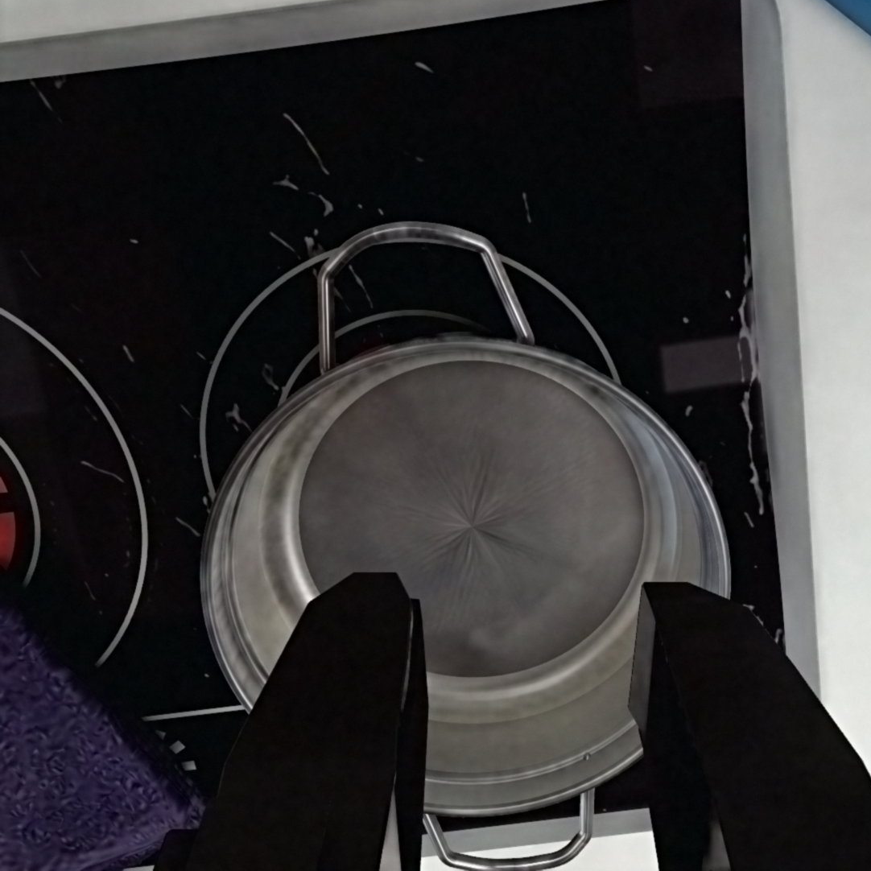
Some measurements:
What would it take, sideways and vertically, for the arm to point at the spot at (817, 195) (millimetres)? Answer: 59 mm right / 27 mm up
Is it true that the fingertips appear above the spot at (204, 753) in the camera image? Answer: yes
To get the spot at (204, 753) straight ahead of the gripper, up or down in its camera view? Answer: down
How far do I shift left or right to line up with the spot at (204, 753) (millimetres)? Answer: 75 mm left
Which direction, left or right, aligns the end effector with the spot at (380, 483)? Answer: left
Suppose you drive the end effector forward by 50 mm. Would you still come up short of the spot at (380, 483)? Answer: yes
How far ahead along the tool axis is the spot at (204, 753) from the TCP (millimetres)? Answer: 61 mm
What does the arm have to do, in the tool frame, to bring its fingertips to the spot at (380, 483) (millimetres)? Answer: 31 mm left / 30 mm down / 74 mm forward
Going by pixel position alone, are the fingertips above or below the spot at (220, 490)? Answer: below
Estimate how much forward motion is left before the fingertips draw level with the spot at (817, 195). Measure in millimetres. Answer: 93 mm
